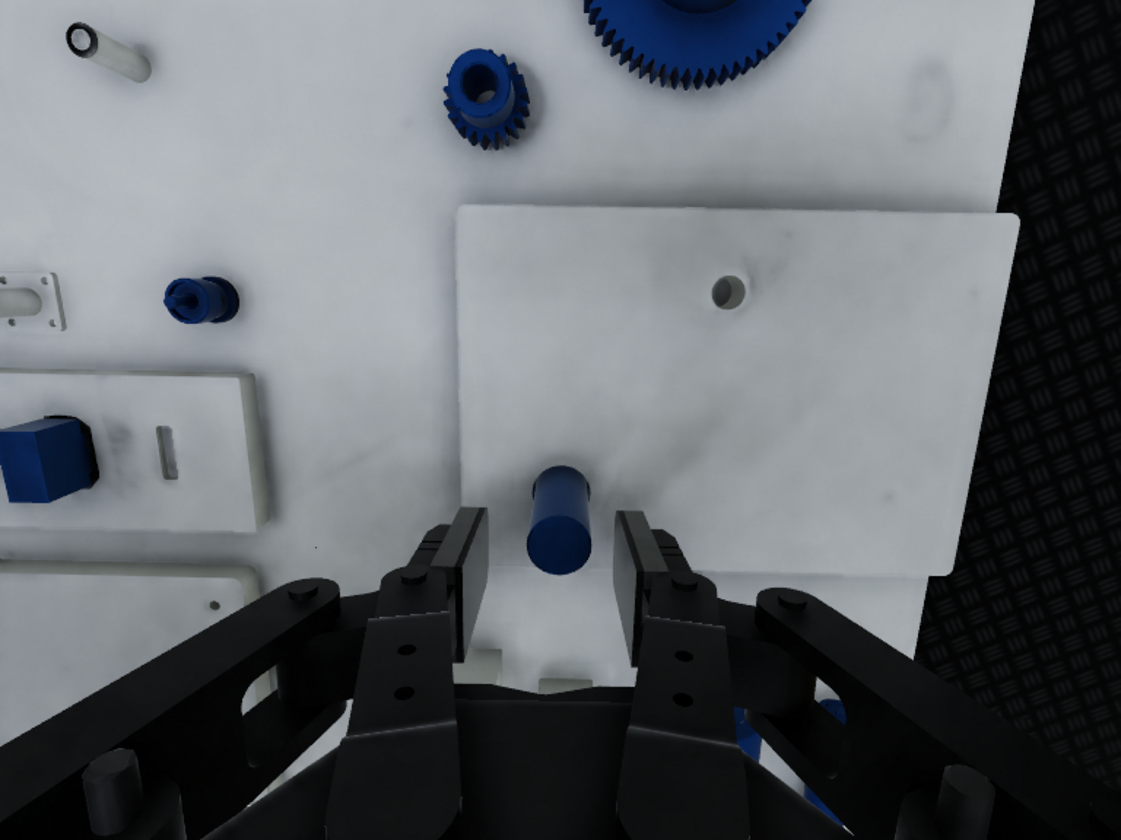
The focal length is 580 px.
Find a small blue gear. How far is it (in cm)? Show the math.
Position in the image: (473, 75)
Endpoints: (472, 49), (499, 146)
Apparent size = √((499 - 472)² + (146 - 49)²) = 101 px
Physical size ≈ 2.6 cm
Distance = focal length × physical size / apparent size = 580 × 2.6 / 101 = 14.9 cm
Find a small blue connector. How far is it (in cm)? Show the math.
Position in the image: (209, 304)
Endpoints: (163, 299), (239, 299)
Apparent size = 239 - 163 = 76 px
Physical size ≈ 2.1 cm
Distance = focal length × physical size / apparent size = 580 × 2.1 / 76 = 16.0 cm
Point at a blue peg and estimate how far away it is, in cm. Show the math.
Position in the image: (562, 508)
Endpoints: (530, 520), (589, 520)
Apparent size = 589 - 530 = 59 px
Physical size ≈ 1.5 cm
Distance = focal length × physical size / apparent size = 580 × 1.5 / 59 = 14.7 cm
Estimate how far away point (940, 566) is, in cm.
17.6
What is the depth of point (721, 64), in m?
0.148
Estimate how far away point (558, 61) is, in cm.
15.7
